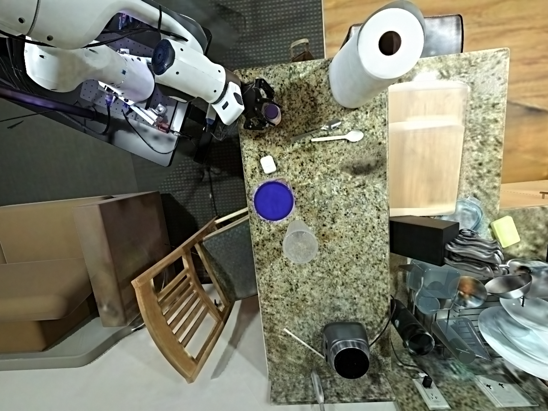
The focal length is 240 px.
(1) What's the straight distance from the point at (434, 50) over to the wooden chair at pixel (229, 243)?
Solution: 1.280 m
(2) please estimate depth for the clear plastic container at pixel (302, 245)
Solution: 0.792 m
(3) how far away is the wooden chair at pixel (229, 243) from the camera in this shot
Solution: 1.233 m
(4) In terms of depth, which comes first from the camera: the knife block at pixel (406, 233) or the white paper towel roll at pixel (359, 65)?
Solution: The white paper towel roll
